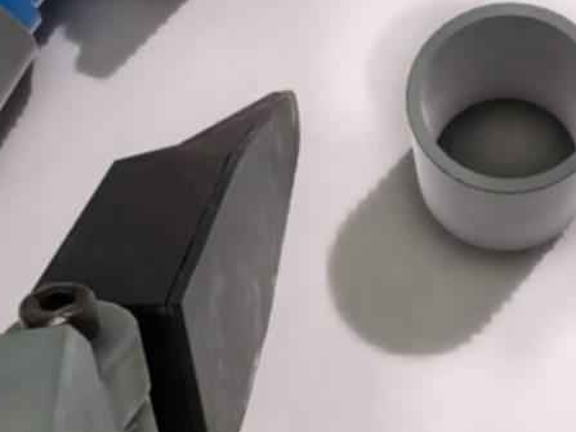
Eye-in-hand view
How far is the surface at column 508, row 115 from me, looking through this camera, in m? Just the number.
0.202
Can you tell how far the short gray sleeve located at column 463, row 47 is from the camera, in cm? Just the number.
17.8
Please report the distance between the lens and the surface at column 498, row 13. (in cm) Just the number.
17.2
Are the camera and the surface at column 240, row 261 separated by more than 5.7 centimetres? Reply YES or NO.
YES
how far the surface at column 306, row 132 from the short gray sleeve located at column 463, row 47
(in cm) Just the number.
4.1
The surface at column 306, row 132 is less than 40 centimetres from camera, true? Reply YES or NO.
YES
